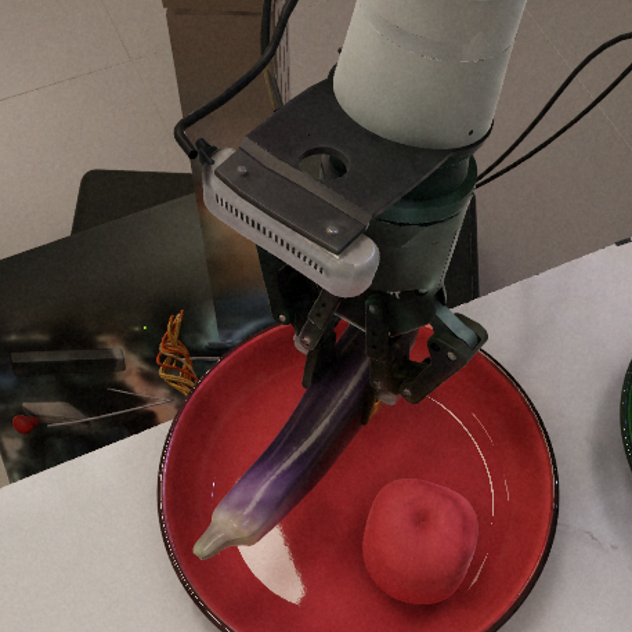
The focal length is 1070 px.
Where along the depth axis is the red apple at (405,562), counting from the camera?
=> About 588 mm from the camera.
Let me check the distance from the spot at (346,405) to the purple eggplant at (339,380).
=> My estimate is 18 mm.
Guess how far the spot at (371,592) is from the lens.
=> The spot at (371,592) sits about 643 mm away.
Answer this for the image: the spot at (368,190) closer to the camera than the spot at (346,405)? Write 1 for yes and 0 for no.
=> 1
depth of the purple eggplant at (339,380)
=> About 621 mm from the camera.
Can you tell how far the spot at (150,256) is from the camera?
=> Depth: 1245 mm.
The spot at (515,14) and the spot at (376,611): which of them is farther from the lens?
=> Looks like the spot at (376,611).
Estimate, in the real 3D scene, the distance from the red apple at (405,562) to the spot at (515,14).
=> Approximately 303 mm.
